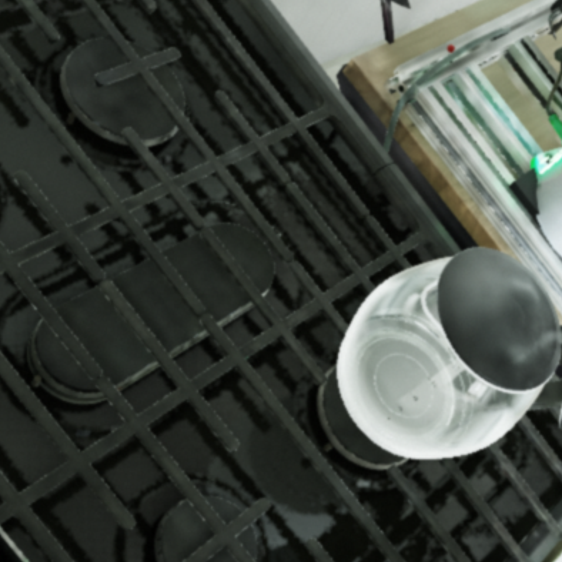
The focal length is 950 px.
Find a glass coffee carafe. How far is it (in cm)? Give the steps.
Pixel: (434, 408)
Opposite edges: (365, 300), (496, 439)
Size in pixels = sqrt((496 - 365)^2 + (439 - 300)^2) = 191 px
True size: about 14.4 cm
Depth = focal length * true size / size in pixels = 950 * 14.4 / 191 = 71.6 cm
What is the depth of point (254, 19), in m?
0.900
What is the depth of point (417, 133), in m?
1.088
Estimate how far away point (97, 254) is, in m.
0.783
